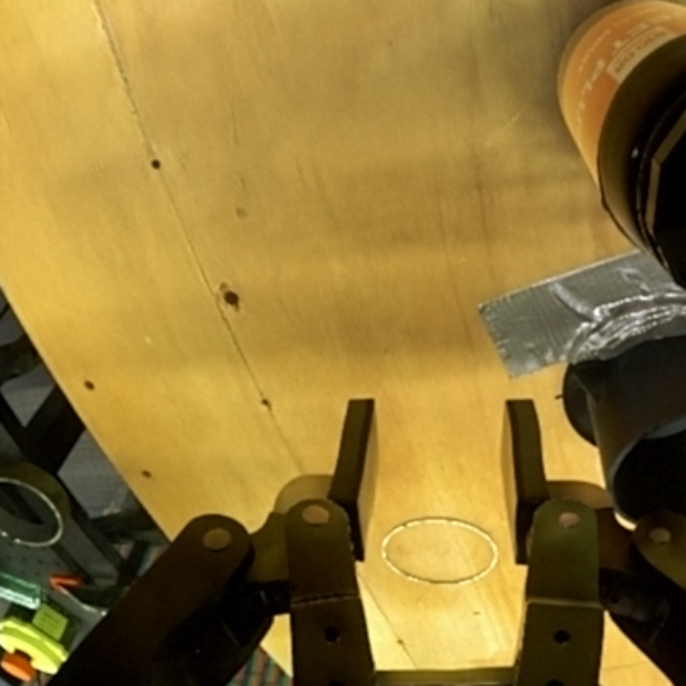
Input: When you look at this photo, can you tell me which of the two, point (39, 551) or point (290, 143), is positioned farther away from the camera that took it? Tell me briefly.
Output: Point (39, 551) is deeper.
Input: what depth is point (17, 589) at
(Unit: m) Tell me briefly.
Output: Maybe 0.569 metres.
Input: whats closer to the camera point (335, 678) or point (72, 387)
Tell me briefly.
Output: Point (335, 678) is in front.
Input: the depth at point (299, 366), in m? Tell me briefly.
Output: 0.333 metres.
